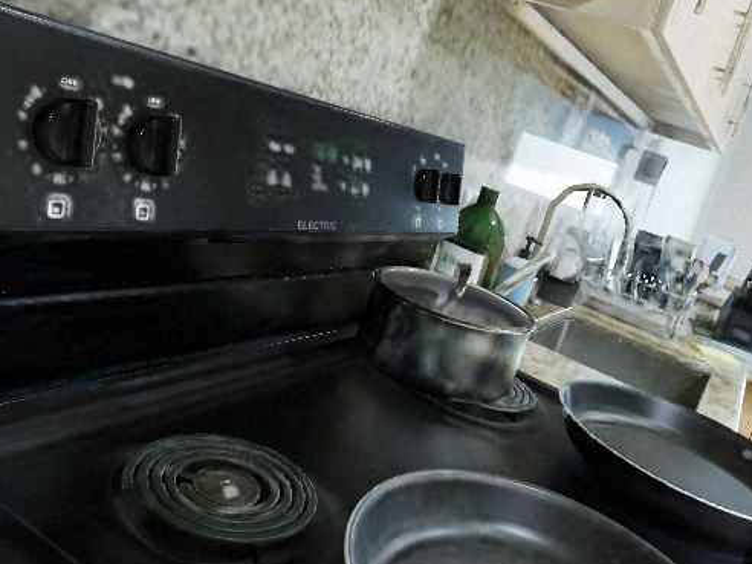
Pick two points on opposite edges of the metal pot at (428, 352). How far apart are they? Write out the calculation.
Physical size ≈ 19.6 cm
Edge pixels: (362, 318), (515, 371)
Size in the image = √((515 − 362)² + (371 − 318)²) = 162 px
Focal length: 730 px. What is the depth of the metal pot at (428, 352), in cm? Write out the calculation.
Depth = focal length × physical size ÷ size in the image = 730 × 19.6 ÷ 162 = 88.3 cm
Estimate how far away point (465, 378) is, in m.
0.830
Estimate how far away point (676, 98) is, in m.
1.967
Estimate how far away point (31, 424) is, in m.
0.535
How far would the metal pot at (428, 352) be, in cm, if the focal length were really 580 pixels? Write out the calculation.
Depth = focal length × physical size ÷ size in the image = 580 × 19.6 ÷ 162 = 70.2 cm
